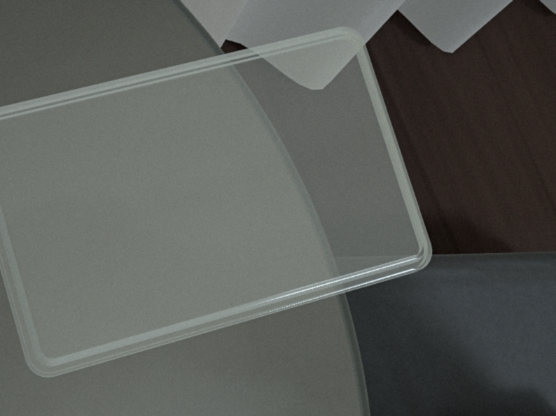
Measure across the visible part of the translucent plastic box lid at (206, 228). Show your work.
True size ≈ 10.8 cm
Edges: (161, 69), (234, 324)
Size in pixels = sqrt((234 - 161)^2 + (324 - 69)^2) = 265 px
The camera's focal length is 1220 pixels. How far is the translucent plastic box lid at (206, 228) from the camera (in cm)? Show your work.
Depth = focal length * true size / size in pixels = 1220 * 10.8 / 265 = 49.7 cm
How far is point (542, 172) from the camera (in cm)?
133.8
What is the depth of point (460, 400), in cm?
107.5
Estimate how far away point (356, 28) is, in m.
1.095
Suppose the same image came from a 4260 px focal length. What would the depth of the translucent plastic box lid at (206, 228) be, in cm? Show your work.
Depth = focal length * true size / size in pixels = 4260 * 10.8 / 265 = 173.6 cm
